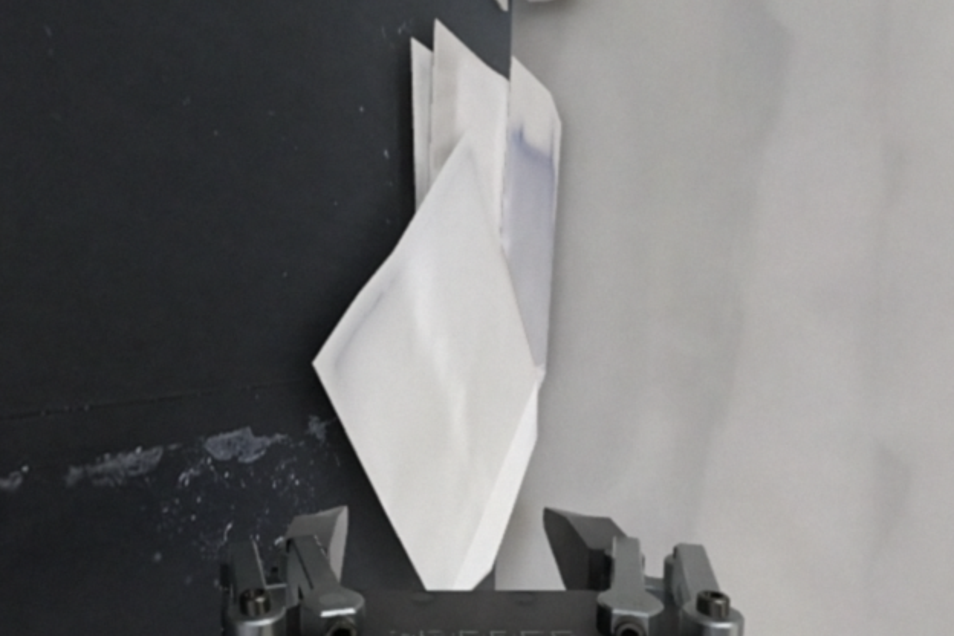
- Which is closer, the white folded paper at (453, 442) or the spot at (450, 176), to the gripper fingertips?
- the white folded paper at (453, 442)
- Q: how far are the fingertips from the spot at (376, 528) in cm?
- 8.5 cm
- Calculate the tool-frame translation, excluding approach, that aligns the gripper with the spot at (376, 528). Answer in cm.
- left: 2.6 cm, down: 3.0 cm
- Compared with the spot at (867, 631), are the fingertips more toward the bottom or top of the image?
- top
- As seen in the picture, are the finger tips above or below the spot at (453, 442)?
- below
